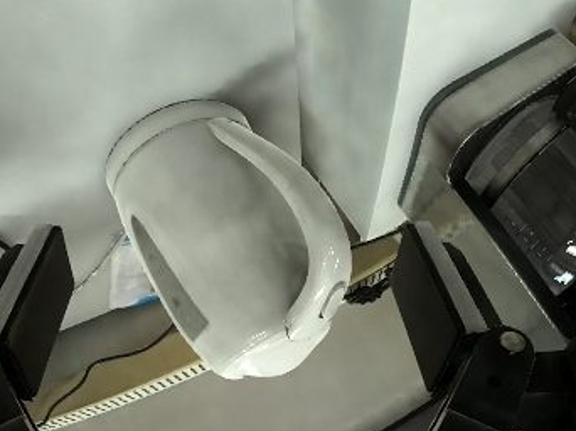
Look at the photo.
As the crow flies, the point at (565, 78) to the white electric kettle at (214, 244) is 0.359 m.
The z-distance from the camera to the white electric kettle at (214, 244) is 0.352 m.
The camera sees the point at (272, 357) at a depth of 0.350 m.
Relative to the camera, the point at (458, 332) sits at a depth of 0.086 m.
The segment joining the point at (58, 406) and the point at (334, 218) has a length of 0.530 m.
The camera is separated from the point at (58, 406) by 0.592 m.
